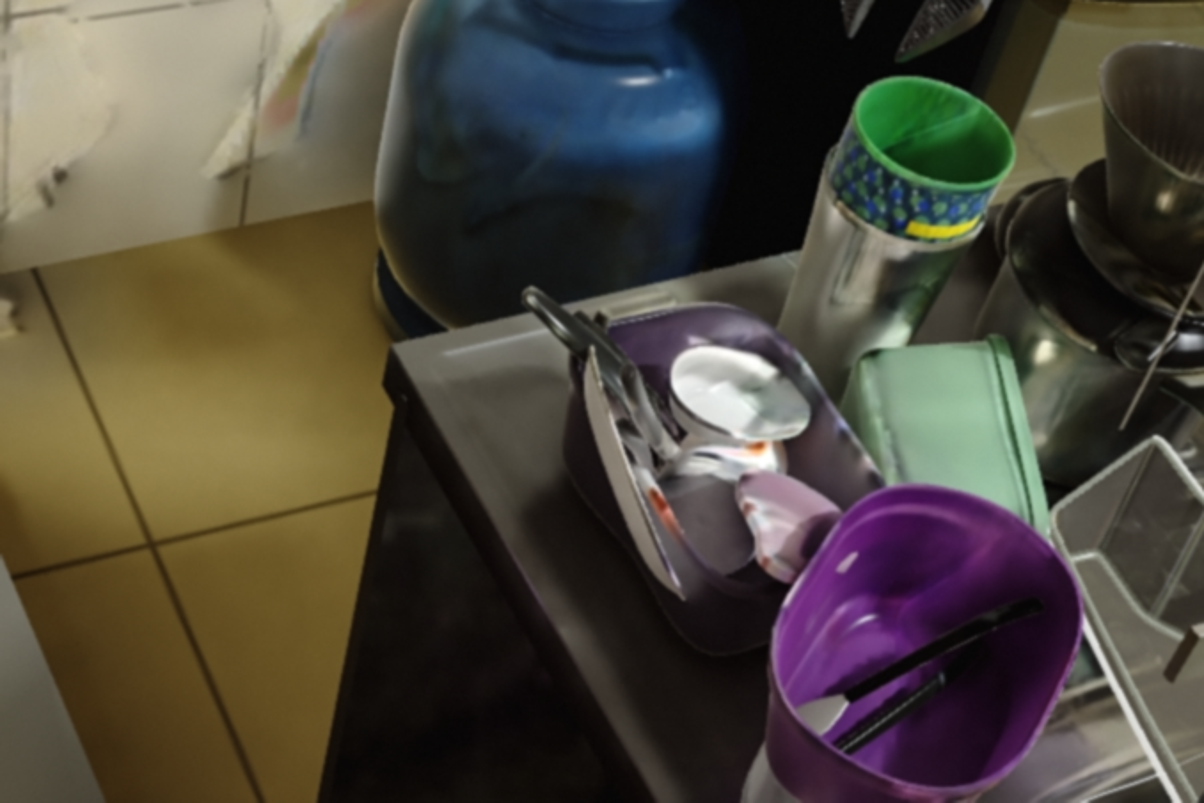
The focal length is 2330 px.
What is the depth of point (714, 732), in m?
1.219
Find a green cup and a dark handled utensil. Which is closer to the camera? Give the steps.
Green cup: pixel (924, 173), depth ≈ 137.0 cm
Dark handled utensil: pixel (631, 379), depth ≈ 116.2 cm
Comparison: 116.2 < 137.0
Closer: dark handled utensil
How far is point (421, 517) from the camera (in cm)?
142.9
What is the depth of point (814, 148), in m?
2.339
